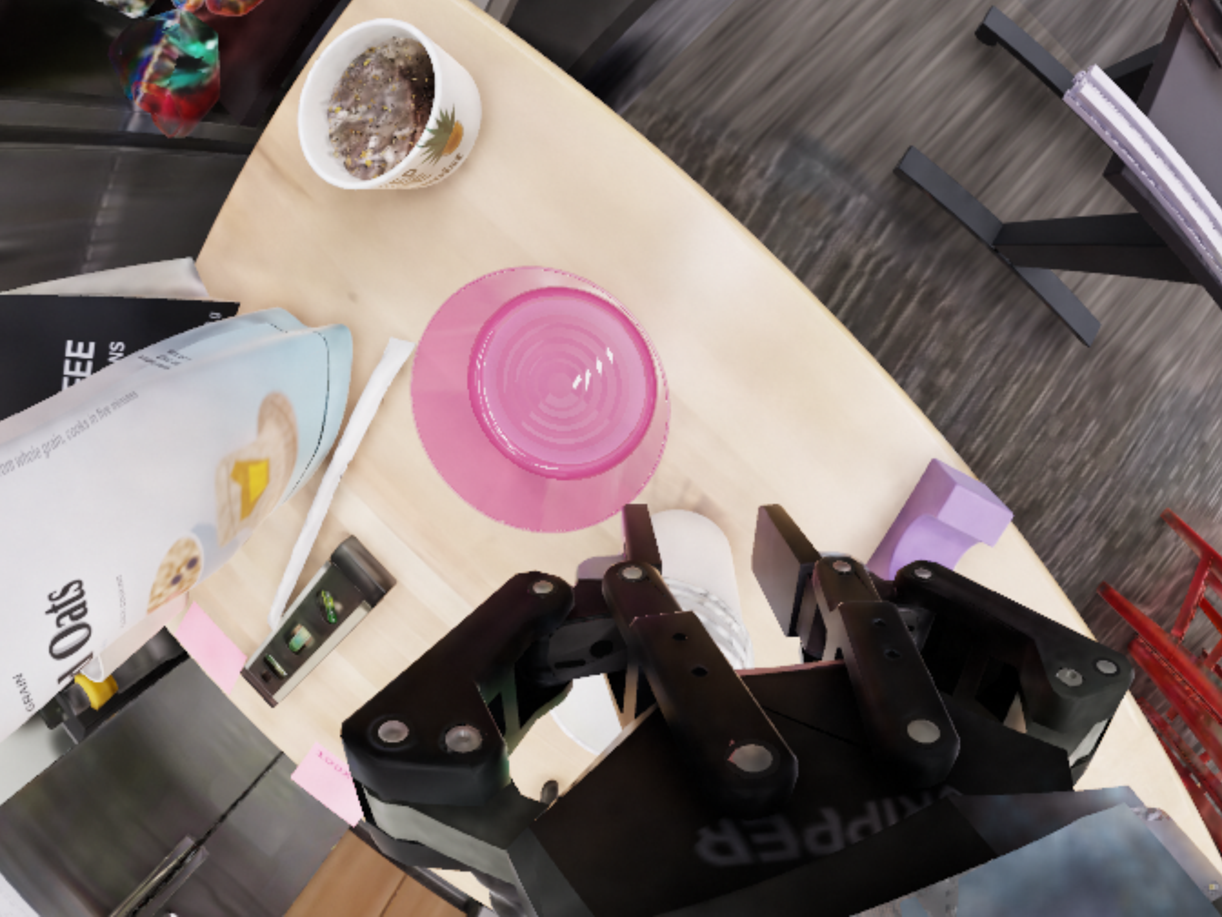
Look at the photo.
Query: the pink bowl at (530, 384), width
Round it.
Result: 12 cm
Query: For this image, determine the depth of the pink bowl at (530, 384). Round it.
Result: 30 cm
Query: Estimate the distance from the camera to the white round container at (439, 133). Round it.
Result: 24 cm
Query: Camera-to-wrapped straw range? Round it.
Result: 33 cm
